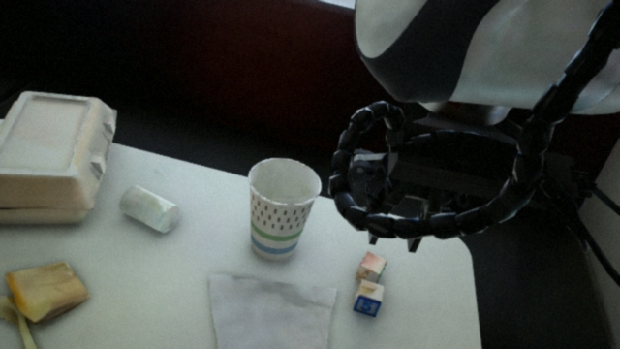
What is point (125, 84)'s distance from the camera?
1310mm

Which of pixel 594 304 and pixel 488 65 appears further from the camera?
pixel 594 304

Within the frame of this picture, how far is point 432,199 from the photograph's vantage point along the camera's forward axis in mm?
460

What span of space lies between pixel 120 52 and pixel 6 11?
32.2 cm

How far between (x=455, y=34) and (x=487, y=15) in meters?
0.015

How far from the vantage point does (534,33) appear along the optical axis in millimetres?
230

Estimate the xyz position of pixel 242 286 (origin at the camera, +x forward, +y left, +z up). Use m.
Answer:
(0.583, 0.081, -0.134)

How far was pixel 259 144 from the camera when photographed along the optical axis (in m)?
1.264

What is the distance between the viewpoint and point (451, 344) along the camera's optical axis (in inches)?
22.80

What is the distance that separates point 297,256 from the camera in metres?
0.645

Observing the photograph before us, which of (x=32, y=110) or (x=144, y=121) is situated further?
(x=144, y=121)

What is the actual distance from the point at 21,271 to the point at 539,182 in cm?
53.2

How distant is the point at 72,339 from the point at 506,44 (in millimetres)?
491

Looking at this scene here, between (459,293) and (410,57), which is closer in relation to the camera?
(410,57)

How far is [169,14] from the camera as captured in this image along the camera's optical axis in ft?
3.902

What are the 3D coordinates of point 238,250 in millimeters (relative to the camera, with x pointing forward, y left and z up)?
(634, 93, -99)

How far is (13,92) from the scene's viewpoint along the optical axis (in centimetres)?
127.4
